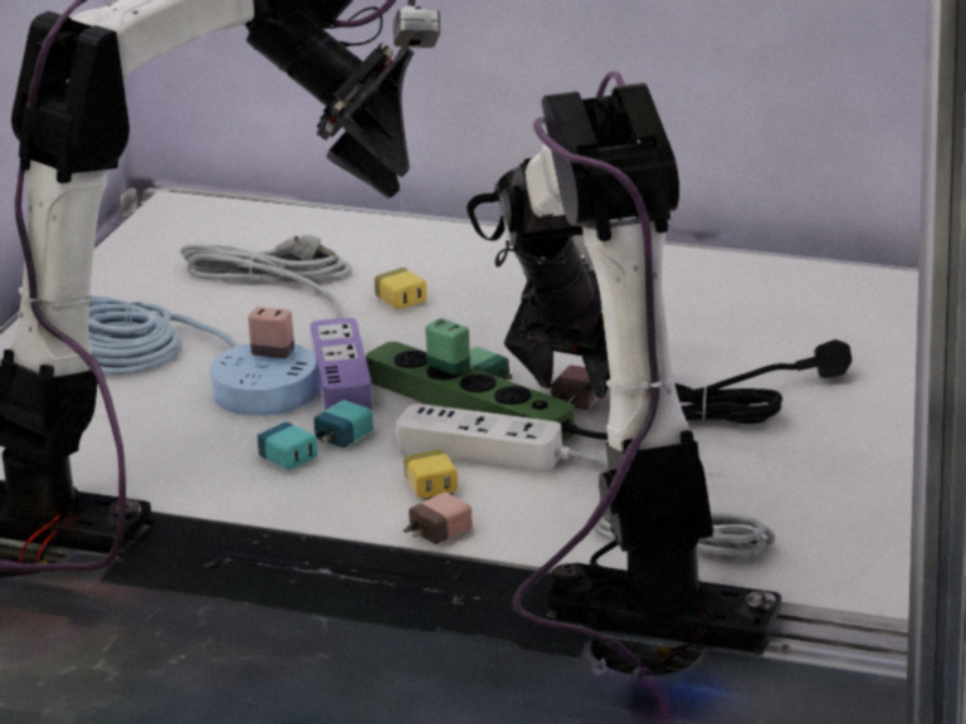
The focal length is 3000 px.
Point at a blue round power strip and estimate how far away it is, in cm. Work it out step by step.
Position in the image: (239, 390)
Edge pixels: (210, 379), (318, 379)
Size in the image = 318 - 210 = 108 px
True size: about 10.9 cm
Distance = focal length * true size / size in the image = 3000 * 10.9 / 108 = 302.8 cm
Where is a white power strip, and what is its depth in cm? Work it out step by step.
Position in the image: (501, 440)
Edge pixels: (396, 426), (569, 449)
Size in the image = sqrt((569 - 396)^2 + (449 - 426)^2) = 175 px
True size: about 17.1 cm
Distance = focal length * true size / size in the image = 3000 * 17.1 / 175 = 293.1 cm
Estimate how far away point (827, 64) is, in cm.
323.0
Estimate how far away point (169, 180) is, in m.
3.594
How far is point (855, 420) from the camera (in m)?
2.956
